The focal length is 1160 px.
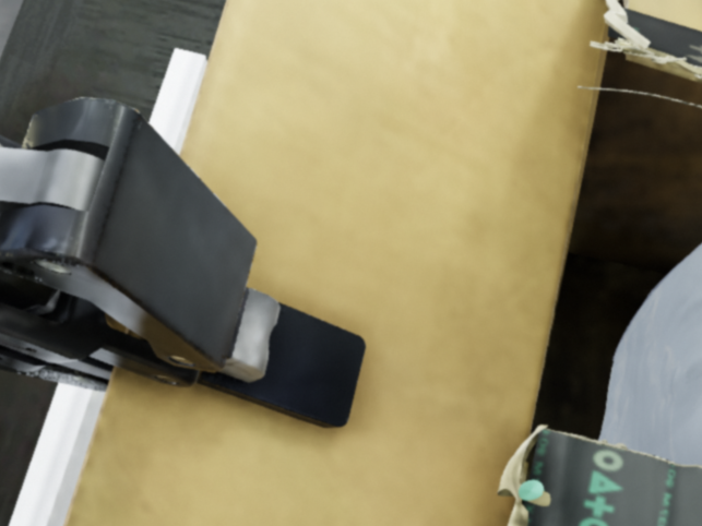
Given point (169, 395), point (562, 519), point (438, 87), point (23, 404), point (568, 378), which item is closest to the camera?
point (169, 395)

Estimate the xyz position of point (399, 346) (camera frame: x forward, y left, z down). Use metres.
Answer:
(0.278, -0.011, 0.020)

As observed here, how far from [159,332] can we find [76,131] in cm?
4.0

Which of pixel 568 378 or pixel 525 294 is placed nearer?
pixel 525 294

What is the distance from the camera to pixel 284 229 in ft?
0.871

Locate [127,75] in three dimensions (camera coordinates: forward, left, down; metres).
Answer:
(1.573, 0.301, -0.252)

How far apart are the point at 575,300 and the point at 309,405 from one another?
0.302 meters

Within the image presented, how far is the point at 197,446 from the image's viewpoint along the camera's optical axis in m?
0.247

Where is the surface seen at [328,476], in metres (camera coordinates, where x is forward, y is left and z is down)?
(0.263, 0.005, 0.048)

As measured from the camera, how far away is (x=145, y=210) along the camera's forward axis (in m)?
0.187

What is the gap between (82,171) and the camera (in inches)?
7.00

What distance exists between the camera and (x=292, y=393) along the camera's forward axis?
0.254 metres

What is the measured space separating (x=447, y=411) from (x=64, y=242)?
0.134 m

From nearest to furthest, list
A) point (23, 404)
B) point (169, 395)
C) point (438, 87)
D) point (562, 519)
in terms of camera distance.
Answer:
point (169, 395), point (562, 519), point (438, 87), point (23, 404)

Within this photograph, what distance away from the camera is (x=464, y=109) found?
0.981ft

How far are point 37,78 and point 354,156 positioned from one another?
137.9 cm

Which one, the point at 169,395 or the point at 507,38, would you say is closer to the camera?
the point at 169,395

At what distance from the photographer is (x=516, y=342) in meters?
0.297

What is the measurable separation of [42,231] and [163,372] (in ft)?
0.208

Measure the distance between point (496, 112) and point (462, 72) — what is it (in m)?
0.014

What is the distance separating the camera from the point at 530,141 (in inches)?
12.22

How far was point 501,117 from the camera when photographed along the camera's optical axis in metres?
0.306

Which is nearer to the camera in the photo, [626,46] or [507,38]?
[626,46]
